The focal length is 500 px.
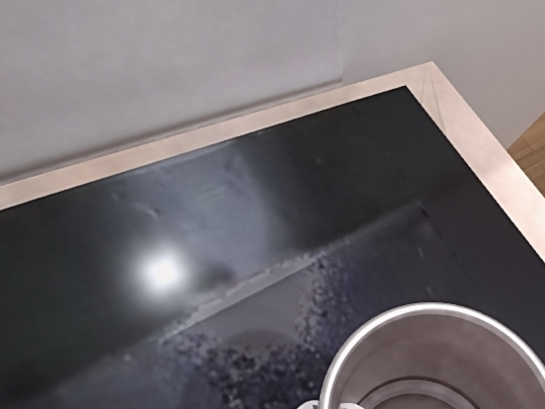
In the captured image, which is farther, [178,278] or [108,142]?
[108,142]

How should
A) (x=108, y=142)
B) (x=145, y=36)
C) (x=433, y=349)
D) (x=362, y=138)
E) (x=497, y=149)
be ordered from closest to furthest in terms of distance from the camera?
(x=433, y=349), (x=145, y=36), (x=108, y=142), (x=362, y=138), (x=497, y=149)

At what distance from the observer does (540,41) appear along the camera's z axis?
57.8 cm

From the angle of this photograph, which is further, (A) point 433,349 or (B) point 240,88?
(B) point 240,88

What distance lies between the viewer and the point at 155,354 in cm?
28.1

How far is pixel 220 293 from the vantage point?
305mm

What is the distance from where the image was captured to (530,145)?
5.104 ft

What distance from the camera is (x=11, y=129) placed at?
28.2 centimetres

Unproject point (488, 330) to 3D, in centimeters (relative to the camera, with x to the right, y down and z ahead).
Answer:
(8.5, 5.0, 18.5)

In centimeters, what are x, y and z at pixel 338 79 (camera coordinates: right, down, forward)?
(5.4, -10.2, 40.6)

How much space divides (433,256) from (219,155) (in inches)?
6.67

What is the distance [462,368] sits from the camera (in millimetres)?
220

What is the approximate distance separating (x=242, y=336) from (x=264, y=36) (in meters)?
0.183

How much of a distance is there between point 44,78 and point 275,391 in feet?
0.658

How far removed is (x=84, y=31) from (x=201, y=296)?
0.495 feet

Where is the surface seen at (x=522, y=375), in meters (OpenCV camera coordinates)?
(0.098, 0.067, 0.180)

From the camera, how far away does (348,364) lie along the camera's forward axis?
191 millimetres

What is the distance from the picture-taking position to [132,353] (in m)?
0.279

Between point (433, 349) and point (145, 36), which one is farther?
point (145, 36)

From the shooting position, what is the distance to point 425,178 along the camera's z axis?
1.272 feet

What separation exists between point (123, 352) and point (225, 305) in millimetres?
59

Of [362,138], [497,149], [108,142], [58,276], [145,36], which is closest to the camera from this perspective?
[145,36]

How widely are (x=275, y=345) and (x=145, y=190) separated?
5.01 inches
